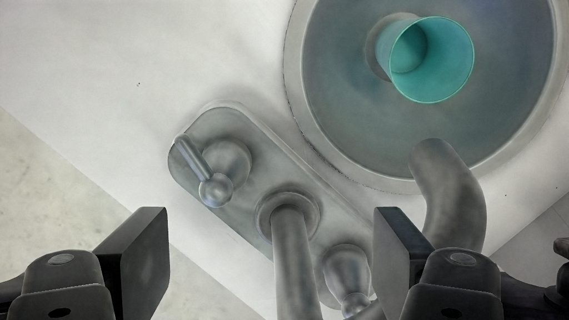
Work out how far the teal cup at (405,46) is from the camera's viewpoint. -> about 34 centimetres
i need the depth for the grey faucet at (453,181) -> about 17 centimetres
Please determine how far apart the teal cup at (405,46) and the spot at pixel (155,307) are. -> about 27 centimetres
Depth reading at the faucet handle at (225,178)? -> about 25 centimetres
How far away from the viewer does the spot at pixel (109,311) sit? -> about 6 centimetres
